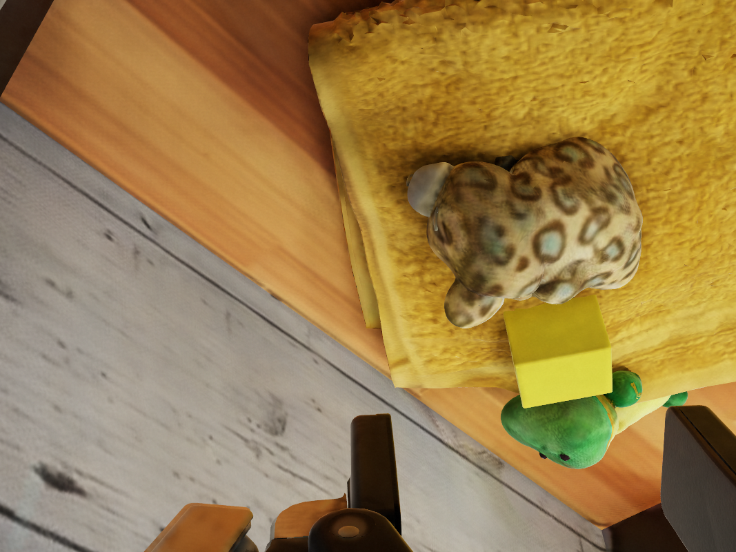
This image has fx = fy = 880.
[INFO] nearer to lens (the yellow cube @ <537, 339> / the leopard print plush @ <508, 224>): the leopard print plush
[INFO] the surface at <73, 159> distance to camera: 26.5 centimetres
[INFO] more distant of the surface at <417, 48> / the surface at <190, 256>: the surface at <190, 256>
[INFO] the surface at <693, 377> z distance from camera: 31.2 centimetres
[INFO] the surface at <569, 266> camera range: 24.0 centimetres
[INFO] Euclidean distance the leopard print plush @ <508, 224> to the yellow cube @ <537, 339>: 5.6 centimetres
